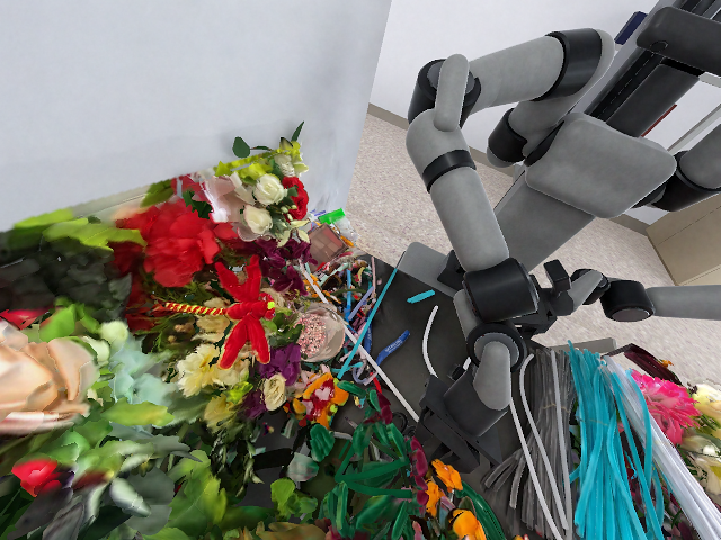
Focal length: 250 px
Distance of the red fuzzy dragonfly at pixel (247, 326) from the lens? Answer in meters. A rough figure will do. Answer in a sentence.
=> That's 0.28 m.
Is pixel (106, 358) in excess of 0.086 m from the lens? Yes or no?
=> yes
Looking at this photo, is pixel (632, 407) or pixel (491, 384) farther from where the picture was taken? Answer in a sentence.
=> Pixel (632, 407) is farther.
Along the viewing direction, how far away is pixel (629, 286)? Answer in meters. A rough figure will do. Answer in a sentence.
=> It's about 0.45 m away.
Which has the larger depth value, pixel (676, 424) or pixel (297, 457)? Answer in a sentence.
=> That's pixel (676, 424).
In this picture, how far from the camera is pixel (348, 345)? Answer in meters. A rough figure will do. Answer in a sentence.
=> The camera is 0.43 m from pixel (348, 345).
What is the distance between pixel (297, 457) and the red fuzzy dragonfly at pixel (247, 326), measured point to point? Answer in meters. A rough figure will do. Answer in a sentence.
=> The distance is about 0.15 m.
